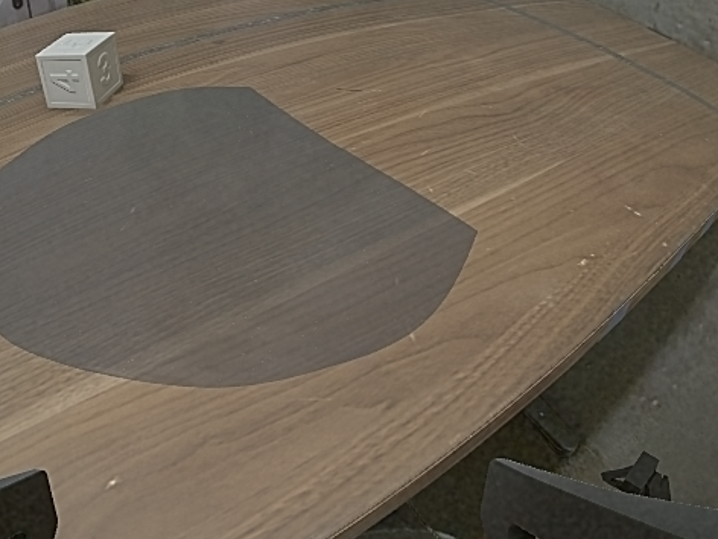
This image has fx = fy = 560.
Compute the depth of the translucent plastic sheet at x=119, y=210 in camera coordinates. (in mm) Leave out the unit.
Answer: 329
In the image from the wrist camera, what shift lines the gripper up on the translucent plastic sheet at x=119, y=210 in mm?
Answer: left 98, then up 29
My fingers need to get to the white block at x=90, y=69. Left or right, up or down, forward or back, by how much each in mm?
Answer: left 153, then up 133, then forward 348
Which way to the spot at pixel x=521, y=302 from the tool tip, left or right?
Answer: right
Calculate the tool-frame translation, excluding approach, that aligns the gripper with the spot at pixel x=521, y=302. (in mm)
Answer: right 127, then down 10
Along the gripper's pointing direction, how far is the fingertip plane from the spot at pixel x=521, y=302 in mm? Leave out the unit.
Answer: 175
